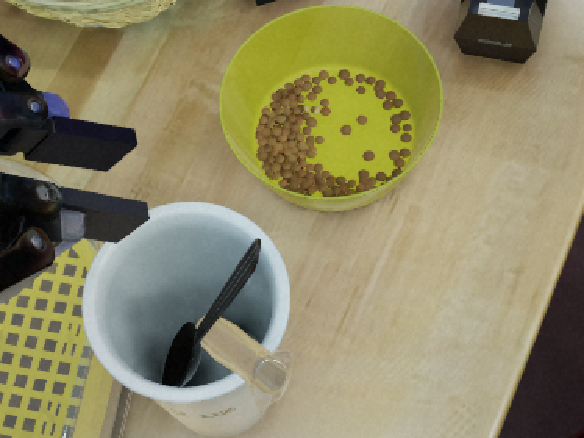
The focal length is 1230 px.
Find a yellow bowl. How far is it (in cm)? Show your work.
Position in the image: (409, 60)
Edge pixels: (256, 178), (405, 28)
Size in the image = √((405 - 256)² + (178 - 28)²) = 211 px
Actual size ≈ 11.8 cm
Distance from the camera = focal length · actual size / size in the image = 1230 · 11.8 / 211 = 68.8 cm
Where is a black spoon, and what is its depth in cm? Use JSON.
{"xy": [183, 346], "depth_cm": 63.1}
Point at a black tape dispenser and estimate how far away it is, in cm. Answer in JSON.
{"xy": [502, 11], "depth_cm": 65.1}
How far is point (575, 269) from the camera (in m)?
1.63
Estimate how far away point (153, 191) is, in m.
0.71
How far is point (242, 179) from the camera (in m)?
0.70
